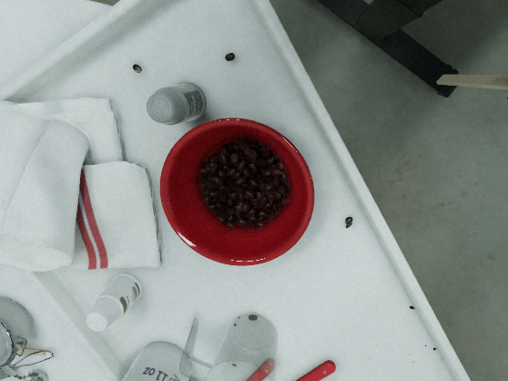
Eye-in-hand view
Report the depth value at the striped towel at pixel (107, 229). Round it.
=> 41 cm
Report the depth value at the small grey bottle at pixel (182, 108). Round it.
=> 32 cm
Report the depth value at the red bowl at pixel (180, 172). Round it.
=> 36 cm
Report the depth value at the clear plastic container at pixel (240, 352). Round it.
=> 37 cm
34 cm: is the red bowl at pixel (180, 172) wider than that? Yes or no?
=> No
